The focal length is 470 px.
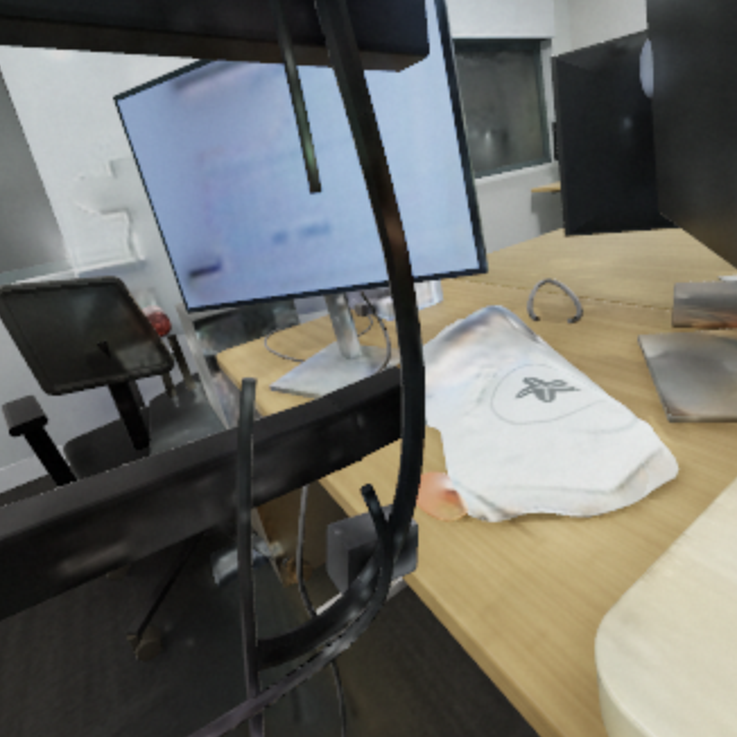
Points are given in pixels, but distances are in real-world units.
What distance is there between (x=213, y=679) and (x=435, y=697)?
0.534m

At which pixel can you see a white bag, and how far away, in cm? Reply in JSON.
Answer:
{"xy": [539, 428], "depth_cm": 48.0}

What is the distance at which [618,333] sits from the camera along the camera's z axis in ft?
2.399

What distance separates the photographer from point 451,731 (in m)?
1.001

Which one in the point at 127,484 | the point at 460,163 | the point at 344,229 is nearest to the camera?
the point at 127,484

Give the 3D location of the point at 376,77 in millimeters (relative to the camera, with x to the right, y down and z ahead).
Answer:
(12, -368, 546)

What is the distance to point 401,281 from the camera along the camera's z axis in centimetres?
13.7

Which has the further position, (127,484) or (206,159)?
(206,159)

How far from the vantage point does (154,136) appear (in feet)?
2.378

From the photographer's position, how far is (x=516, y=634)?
1.134 feet

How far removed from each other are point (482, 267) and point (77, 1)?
1.820 feet

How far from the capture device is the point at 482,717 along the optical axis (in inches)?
39.47

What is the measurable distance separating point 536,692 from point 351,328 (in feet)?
2.020

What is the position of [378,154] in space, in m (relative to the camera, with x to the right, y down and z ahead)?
(0.003, -0.059, 0.121)

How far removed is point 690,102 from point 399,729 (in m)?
1.189

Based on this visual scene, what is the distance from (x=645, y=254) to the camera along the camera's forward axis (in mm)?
1109

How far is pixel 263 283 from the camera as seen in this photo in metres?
0.764

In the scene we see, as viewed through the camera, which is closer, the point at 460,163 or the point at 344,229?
the point at 460,163
